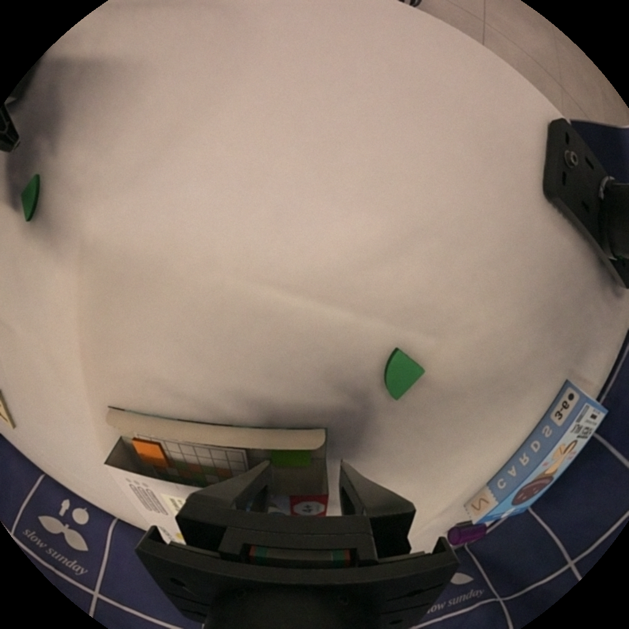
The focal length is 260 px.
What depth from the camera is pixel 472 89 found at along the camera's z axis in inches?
3.58

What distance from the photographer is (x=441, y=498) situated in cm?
20.3

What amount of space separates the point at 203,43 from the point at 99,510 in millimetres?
525

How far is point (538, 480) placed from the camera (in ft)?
0.57

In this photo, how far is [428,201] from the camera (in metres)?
0.11

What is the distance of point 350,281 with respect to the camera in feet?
0.41

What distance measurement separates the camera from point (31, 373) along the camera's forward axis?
0.14 m

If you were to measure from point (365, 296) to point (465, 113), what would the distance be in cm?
12.4

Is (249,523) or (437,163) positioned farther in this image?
(437,163)

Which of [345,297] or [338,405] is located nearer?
[345,297]

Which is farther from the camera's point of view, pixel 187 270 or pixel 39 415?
pixel 39 415

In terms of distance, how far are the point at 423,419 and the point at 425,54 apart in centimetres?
23.4

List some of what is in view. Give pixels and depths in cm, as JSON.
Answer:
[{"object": "purple cylinder", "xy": [475, 531], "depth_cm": 22.1}, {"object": "green quarter circle tile", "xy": [404, 373], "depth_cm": 13.9}, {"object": "blue card game box", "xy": [553, 444], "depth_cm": 15.1}, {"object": "orange square tile", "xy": [154, 456], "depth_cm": 14.8}]

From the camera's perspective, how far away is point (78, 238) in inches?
4.21

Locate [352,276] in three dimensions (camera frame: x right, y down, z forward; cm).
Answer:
(1.8, -1.9, 12.5)

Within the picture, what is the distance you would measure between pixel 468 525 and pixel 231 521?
0.37 m

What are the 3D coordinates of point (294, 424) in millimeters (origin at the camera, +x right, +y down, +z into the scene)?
(-13, 69, 153)

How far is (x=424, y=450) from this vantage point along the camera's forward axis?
17.0cm
